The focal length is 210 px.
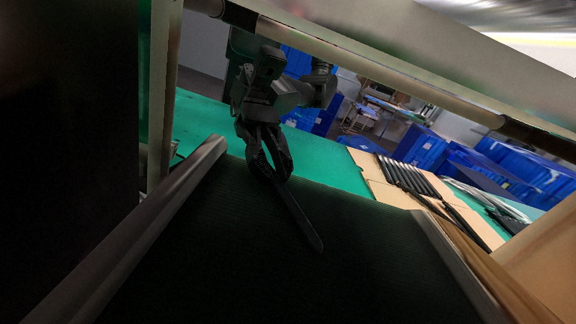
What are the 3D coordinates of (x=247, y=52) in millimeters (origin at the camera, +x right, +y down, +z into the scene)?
(-146, -389, 757)

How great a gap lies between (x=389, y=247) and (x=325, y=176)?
1.067 ft

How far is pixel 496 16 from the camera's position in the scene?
5.04 inches

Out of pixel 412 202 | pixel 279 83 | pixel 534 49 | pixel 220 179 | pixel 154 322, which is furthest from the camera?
pixel 412 202

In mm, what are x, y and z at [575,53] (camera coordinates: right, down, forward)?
(178, -67, 131)

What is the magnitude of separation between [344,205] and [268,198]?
154 millimetres

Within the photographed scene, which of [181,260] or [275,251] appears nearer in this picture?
[181,260]

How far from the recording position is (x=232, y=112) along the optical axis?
0.501 m

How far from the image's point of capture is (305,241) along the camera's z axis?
296 mm

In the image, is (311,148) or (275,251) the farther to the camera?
(311,148)

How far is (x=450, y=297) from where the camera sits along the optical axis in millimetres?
305

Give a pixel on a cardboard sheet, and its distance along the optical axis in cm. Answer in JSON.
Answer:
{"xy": [372, 166], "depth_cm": 84.5}

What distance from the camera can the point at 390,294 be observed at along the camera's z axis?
275 millimetres

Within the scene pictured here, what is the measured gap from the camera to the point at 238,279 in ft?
0.745

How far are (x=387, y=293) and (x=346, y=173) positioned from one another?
473 mm

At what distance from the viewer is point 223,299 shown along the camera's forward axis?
0.206 m

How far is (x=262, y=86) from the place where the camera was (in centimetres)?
42.3

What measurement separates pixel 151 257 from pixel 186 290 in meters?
0.051
